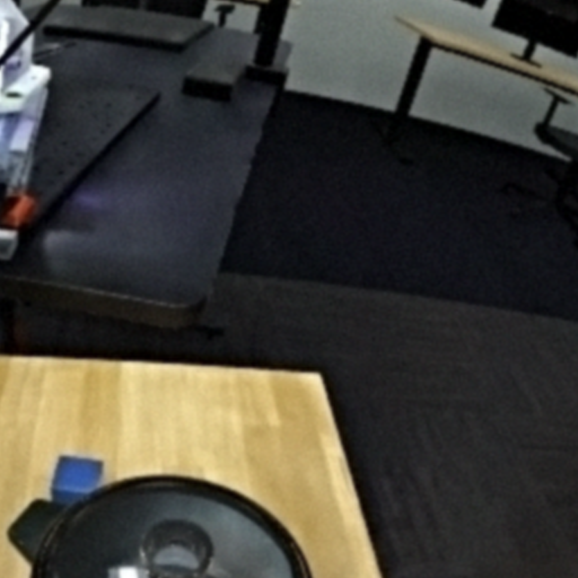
Q1. If I'm looking through this camera, how far away is point (531, 423)? Reply in plain English.
A1. The distance between the camera and point (531, 423) comes out to 5.9ft.

Q2. Range to point (57, 425)? Reply in plain English.
A2. In this image, the depth of point (57, 425) is roughly 1.3ft.

Q3. Tell me which of point (387, 425) and point (16, 434) is more distant from the lens. Reply in plain English.
A3. Between point (16, 434) and point (387, 425), the one that lies farther from the camera is point (387, 425).

Q4. Which has the larger distance to the camera, point (375, 362) or point (418, 484)? Reply in plain English.
A4. Between point (375, 362) and point (418, 484), the more distant from the lens is point (375, 362).

